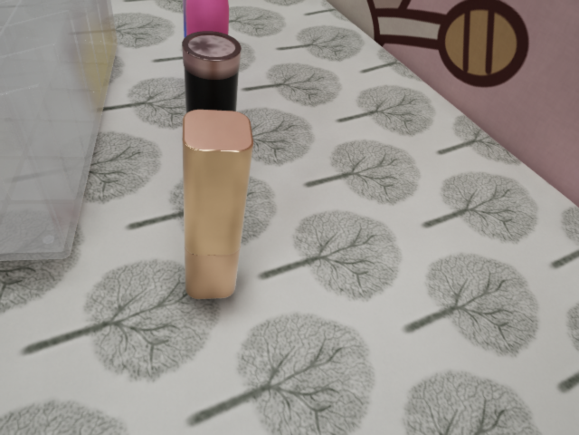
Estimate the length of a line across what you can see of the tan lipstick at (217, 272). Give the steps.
True size ≈ 1.9 cm
Edge pixels: (184, 272), (236, 272)
Size in pixels = 236 − 184 = 52 px
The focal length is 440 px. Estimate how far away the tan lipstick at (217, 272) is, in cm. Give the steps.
Depth = focal length × true size ÷ size in pixels = 440 × 1.9 ÷ 52 = 16.1 cm
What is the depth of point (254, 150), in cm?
24.0
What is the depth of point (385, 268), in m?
0.199
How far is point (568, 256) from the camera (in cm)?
21.7
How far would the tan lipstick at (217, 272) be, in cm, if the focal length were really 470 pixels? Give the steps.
Depth = focal length × true size ÷ size in pixels = 470 × 1.9 ÷ 52 = 17.2 cm
